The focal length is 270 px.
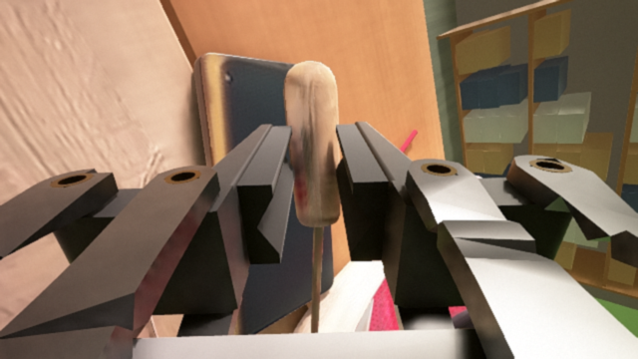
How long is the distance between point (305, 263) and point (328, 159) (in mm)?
98

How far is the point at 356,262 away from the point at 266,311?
84 mm

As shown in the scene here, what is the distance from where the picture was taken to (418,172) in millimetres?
47

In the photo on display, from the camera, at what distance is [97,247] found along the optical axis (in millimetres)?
30

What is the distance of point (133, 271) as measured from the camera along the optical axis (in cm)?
2.6

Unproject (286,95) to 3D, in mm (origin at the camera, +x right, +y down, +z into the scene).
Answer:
(-13, -33, 106)

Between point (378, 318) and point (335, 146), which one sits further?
point (378, 318)

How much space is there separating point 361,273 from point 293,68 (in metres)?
0.161

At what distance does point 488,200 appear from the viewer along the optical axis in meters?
0.038

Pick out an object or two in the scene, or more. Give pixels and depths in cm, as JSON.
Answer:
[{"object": "awl", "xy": [317, 120], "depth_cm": 10.3}]

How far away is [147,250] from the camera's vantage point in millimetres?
29

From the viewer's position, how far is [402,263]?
0.051 metres

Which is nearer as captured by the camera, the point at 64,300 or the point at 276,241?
the point at 64,300

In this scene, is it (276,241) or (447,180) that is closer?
(447,180)

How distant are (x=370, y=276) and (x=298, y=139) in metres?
0.140

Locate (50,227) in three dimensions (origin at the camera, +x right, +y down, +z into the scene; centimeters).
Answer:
(-3.8, 0.7, 3.8)

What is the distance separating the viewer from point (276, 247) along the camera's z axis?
2.55 inches

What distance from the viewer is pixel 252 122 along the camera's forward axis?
144 millimetres
